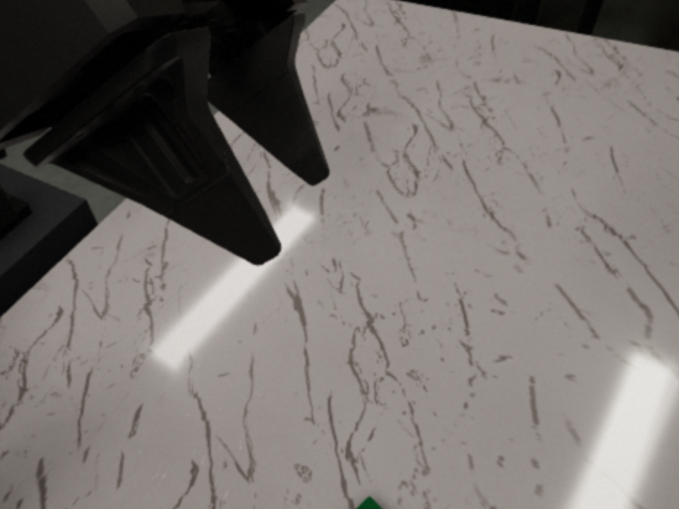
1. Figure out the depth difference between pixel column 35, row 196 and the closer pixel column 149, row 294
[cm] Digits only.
9.0
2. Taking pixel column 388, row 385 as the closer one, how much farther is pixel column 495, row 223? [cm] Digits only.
11.1
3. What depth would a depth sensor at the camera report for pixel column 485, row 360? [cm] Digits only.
46.6
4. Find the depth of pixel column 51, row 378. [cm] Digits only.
45.7
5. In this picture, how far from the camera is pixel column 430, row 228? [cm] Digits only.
55.9
